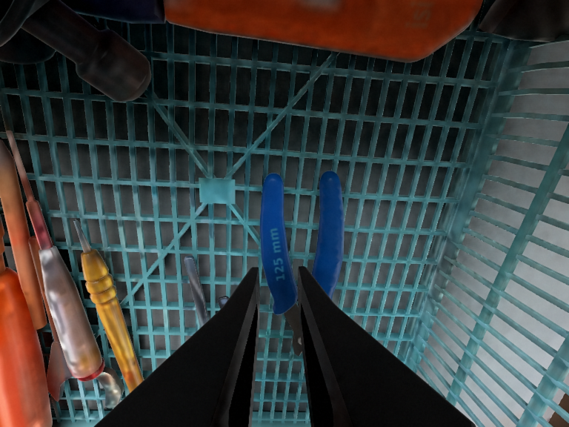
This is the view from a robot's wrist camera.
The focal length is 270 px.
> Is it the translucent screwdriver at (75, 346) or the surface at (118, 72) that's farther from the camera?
The translucent screwdriver at (75, 346), by depth.
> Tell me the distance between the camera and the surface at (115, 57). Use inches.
I'd estimate 3.7 in.
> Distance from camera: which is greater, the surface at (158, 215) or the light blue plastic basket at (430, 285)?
Looks like the light blue plastic basket at (430, 285).
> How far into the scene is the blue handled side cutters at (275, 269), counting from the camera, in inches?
Approximately 5.5 in.
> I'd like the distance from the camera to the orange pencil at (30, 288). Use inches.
The depth is 5.5 in.
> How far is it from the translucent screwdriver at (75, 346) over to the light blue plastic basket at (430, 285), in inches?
Somewhere around 7.9 in.
